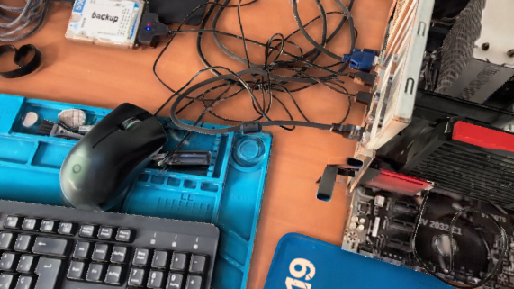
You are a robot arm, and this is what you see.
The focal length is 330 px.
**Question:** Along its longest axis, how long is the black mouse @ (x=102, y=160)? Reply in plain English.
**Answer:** The length of the black mouse @ (x=102, y=160) is about 4.9 in.

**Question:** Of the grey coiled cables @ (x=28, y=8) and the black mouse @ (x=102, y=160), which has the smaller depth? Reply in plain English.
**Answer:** Looking at the grey coiled cables @ (x=28, y=8) and the black mouse @ (x=102, y=160), what sits nearer the lens is the black mouse.

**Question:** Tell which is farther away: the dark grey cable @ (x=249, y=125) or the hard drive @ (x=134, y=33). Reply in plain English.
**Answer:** Ranking the dark grey cable @ (x=249, y=125) and the hard drive @ (x=134, y=33) by depth, the farther comes out as the hard drive.

